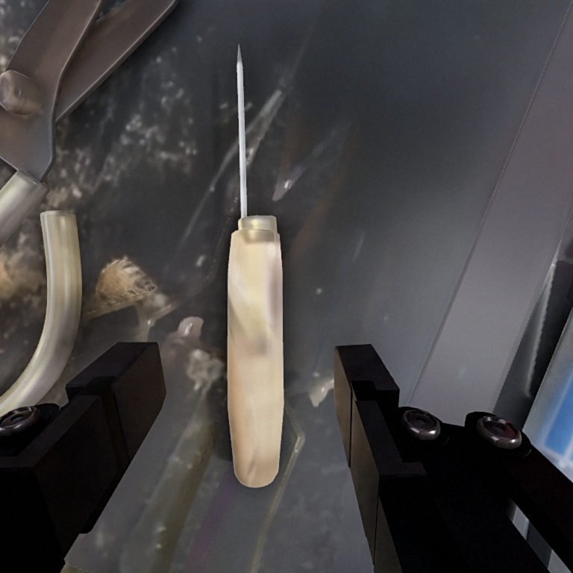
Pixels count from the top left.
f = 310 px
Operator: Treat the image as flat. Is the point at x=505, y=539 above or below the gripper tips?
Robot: below
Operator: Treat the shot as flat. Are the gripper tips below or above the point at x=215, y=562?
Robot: above
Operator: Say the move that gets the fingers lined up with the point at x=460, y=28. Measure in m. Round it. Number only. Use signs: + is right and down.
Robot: [0.08, -0.10]
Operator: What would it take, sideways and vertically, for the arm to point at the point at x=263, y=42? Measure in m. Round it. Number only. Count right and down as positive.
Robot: [0.00, -0.10]
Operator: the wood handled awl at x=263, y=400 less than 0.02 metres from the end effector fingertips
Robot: no
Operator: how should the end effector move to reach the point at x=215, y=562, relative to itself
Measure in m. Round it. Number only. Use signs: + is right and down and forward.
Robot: [-0.02, 0.10, 0.02]
